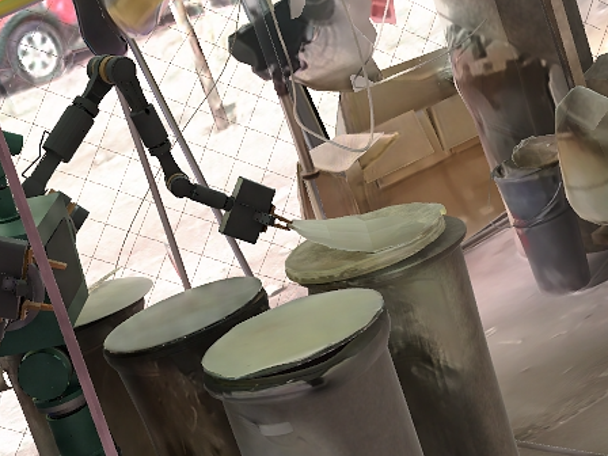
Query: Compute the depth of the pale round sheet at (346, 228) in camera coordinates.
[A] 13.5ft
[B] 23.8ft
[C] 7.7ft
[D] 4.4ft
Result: A
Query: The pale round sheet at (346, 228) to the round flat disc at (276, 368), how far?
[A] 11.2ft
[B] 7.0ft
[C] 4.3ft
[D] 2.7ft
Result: D
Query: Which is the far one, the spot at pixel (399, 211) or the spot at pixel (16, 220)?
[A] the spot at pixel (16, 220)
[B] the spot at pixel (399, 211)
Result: B
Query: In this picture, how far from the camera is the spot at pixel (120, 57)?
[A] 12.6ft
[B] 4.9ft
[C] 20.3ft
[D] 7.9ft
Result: A
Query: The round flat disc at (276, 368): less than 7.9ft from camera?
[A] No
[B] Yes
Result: A
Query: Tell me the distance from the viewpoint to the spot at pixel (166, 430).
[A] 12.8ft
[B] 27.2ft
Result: A
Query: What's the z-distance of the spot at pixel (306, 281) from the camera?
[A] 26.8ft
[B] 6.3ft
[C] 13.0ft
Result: C
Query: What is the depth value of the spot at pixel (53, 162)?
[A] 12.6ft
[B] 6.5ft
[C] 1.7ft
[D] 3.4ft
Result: A
